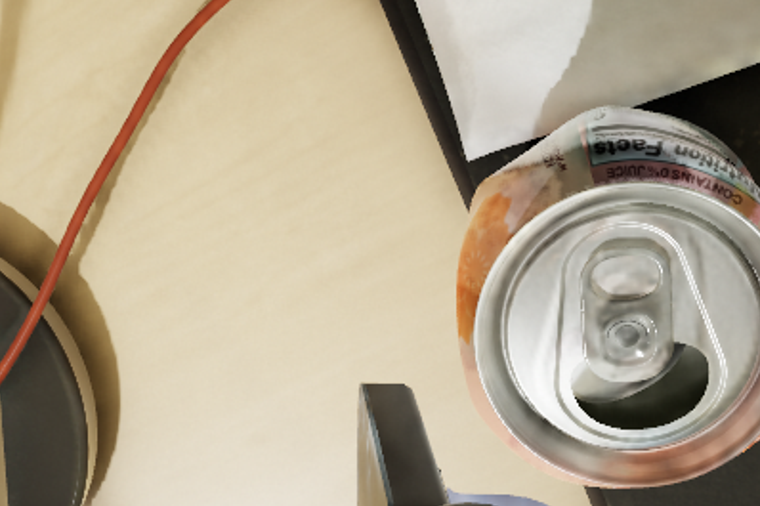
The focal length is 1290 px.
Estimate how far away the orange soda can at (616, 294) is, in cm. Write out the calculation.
Physical size ≈ 6.5 cm
Edges: (520, 156), (731, 458)
Apparent size = √((731 - 520)² + (458 - 156)²) = 368 px
Depth = focal length · physical size / apparent size = 1290 · 6.5 / 368 = 22.8 cm
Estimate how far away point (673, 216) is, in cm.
21.7
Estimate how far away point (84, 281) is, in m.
0.374
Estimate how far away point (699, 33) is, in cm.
30.5
